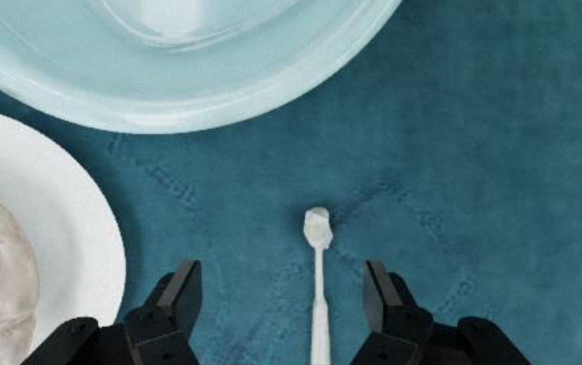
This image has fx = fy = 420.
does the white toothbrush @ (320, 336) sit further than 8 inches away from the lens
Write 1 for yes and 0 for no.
1
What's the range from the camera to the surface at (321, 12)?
9.0 inches.
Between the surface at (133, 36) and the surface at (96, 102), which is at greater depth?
The surface at (133, 36).
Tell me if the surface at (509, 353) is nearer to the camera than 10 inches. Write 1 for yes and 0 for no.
1
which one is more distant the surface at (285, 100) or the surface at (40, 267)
The surface at (40, 267).
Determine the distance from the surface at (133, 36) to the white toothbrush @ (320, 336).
9.7 inches.
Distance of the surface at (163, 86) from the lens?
8.6 inches.
